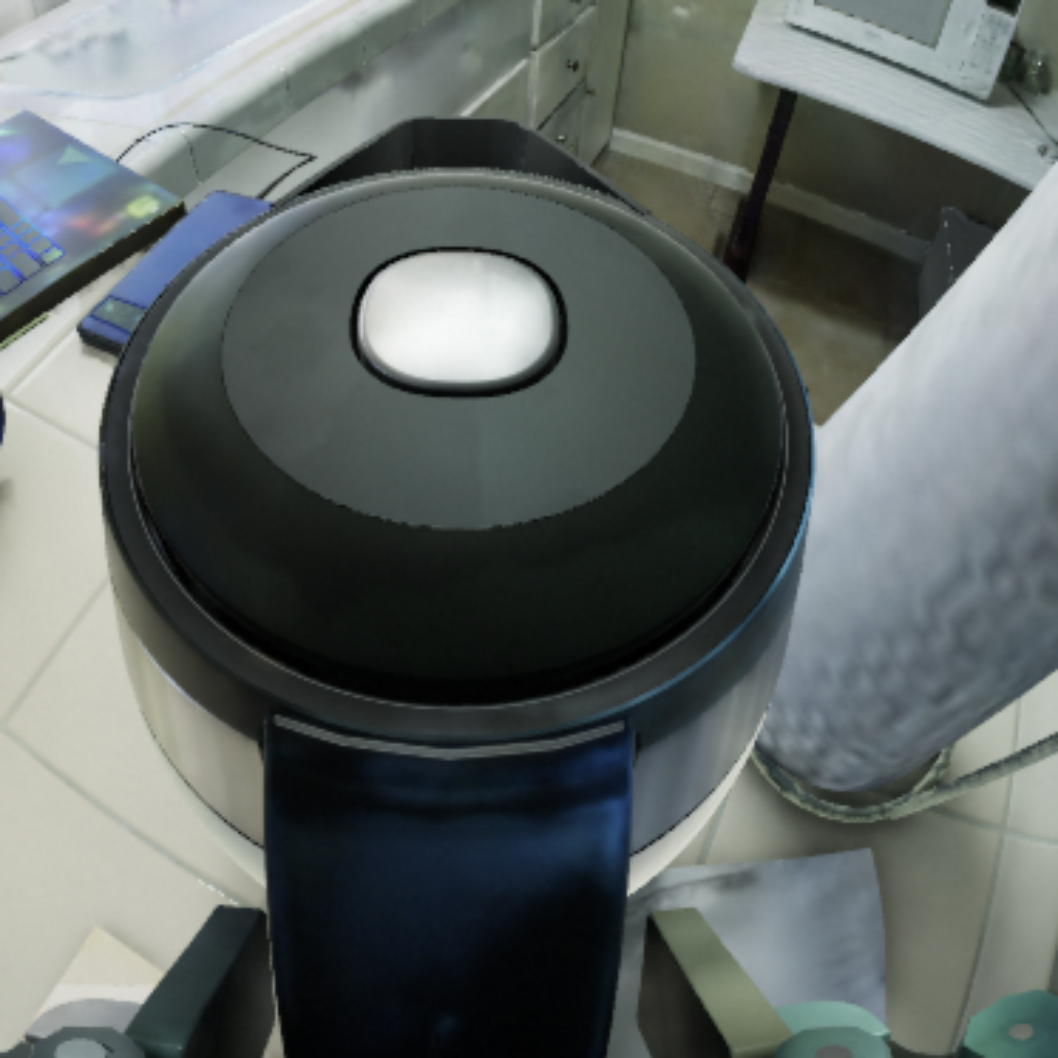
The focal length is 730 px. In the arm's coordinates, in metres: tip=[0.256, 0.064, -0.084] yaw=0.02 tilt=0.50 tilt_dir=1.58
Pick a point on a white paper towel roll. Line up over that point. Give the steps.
White paper towel roll: pixel (1039, 429)
Where the gripper would land: (456, 960)
Error right in the picture ≈ 0.136 m
Error up in the picture ≈ 0.088 m
Picture right, in the arm's axes = (cos(yaw), sin(yaw)) = (cos(0.02), sin(0.02)) = (1.000, 0.020)
Picture up, in the arm's axes = (-sin(yaw), cos(yaw)) = (-0.020, 1.000)
Move = error right × picture right + error up × picture up = 0.136 × (1.000, 0.020) + 0.088 × (-0.020, 1.000) = (0.134, 0.091) m
Target = tip + move = (0.256, 0.064) + (0.134, 0.091) = (0.390, 0.155) m
Length of the move = √(0.134² + 0.091²) = 0.162 m
Lined up to begin with (within 0.02 m)? 0.162 ≥ 0.02, so no
